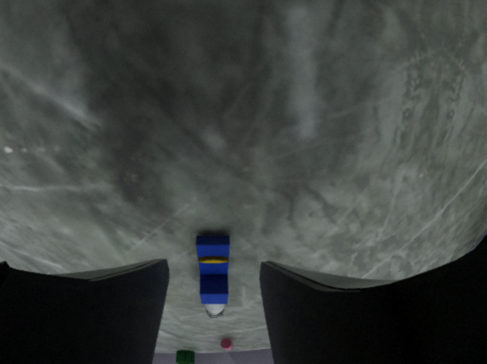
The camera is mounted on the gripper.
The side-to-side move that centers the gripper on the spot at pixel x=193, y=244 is 0.010 metres left.
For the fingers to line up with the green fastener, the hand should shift 0.051 metres left.
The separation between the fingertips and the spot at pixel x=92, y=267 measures 0.097 metres.
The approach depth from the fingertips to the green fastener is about 0.067 metres.
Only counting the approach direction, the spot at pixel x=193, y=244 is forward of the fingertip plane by 0.022 metres.
